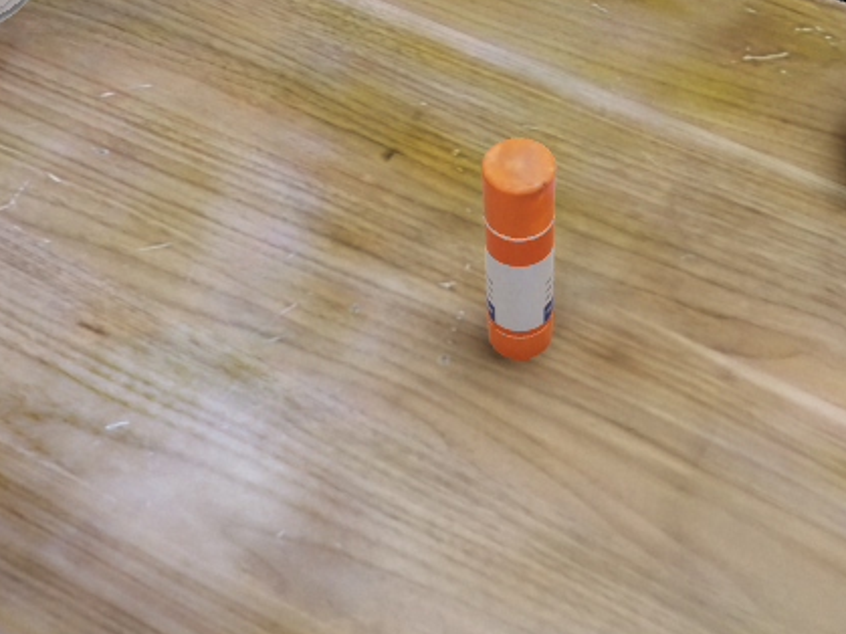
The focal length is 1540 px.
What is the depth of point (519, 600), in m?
0.55
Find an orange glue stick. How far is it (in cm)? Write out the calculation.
Pixel: (519, 318)
Endpoints: (486, 287), (553, 287)
Apparent size = 553 - 486 = 67 px
Physical size ≈ 2.5 cm
Depth = focal length × physical size / apparent size = 1540 × 2.5 / 67 = 57.5 cm
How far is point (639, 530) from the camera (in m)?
0.57
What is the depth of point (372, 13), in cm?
74.5
